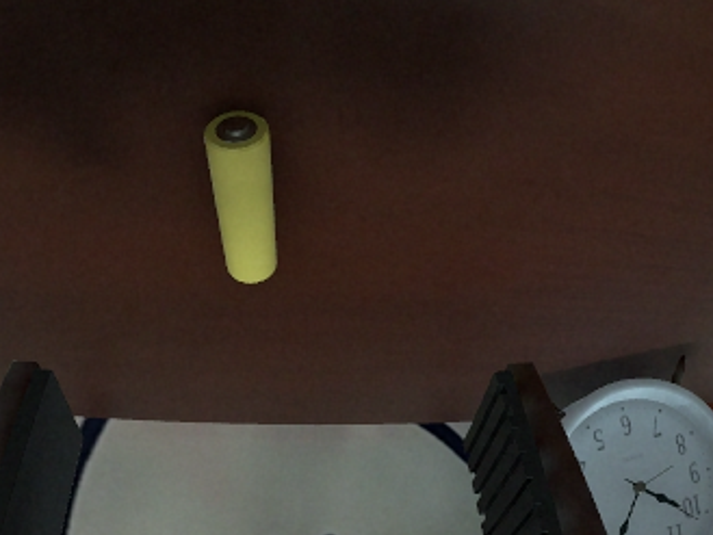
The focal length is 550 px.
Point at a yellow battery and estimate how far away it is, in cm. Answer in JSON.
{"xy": [230, 146], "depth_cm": 11.0}
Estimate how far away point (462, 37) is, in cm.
10.0
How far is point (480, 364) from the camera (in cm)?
22.8
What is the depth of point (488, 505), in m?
0.08
